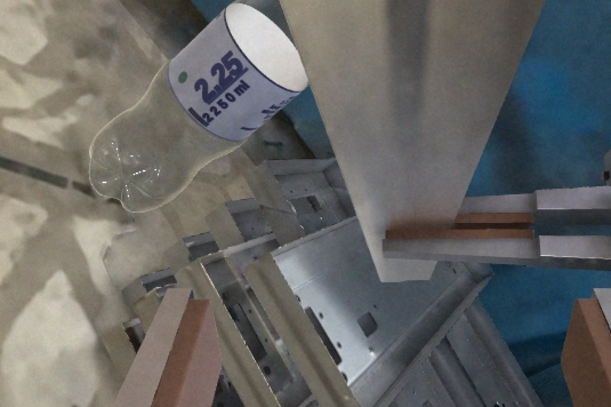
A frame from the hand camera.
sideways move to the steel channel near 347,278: left 26 mm
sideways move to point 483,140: right 17 mm
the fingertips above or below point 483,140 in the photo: below
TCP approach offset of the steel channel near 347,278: 325 mm
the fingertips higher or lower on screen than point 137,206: lower
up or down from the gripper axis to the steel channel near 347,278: down
